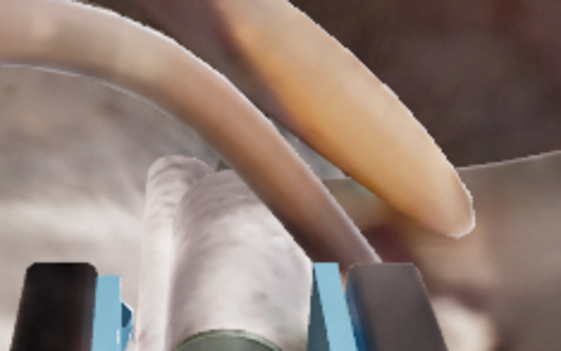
Find the distance between point 519,13 and the camera. Report lengths in inches.
Answer: 7.1in
Find the depth of point 306,297. Report lengths in inches.
Answer: 4.5in
Estimate the camera's range to point 251,302. Report lengths in inches.
Answer: 4.3in
point 397,325 or point 266,213 nearer to camera
Answer: point 397,325
Quick one: point 206,297 nearer the lens than point 469,111? Return a boolean.
Answer: true
How far off is point 397,325 from point 519,13? Report lengths in inches.
Answer: 3.8in
Estimate the distance that separates point 206,297 and point 266,213. Report lengths in inches.
Answer: 0.5in
